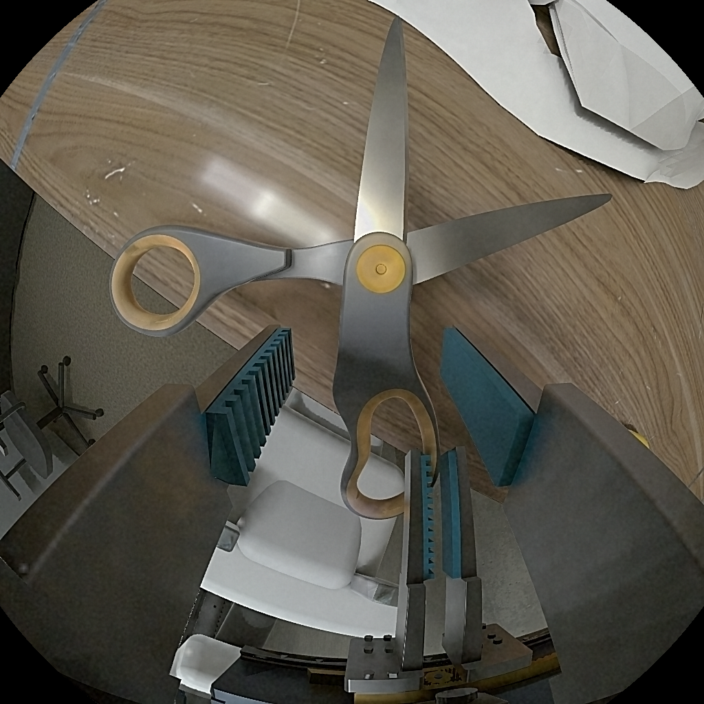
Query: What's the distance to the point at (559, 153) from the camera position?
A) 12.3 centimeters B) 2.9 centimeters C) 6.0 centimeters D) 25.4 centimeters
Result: A)
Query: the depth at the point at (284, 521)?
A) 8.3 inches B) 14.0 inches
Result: B)
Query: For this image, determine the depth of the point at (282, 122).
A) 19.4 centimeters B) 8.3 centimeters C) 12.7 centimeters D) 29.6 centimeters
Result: C)
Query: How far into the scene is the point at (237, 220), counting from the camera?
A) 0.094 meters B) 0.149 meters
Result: B)
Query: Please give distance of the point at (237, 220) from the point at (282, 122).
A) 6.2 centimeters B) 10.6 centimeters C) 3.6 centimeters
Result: A)
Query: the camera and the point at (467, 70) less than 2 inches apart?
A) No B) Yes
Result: A)
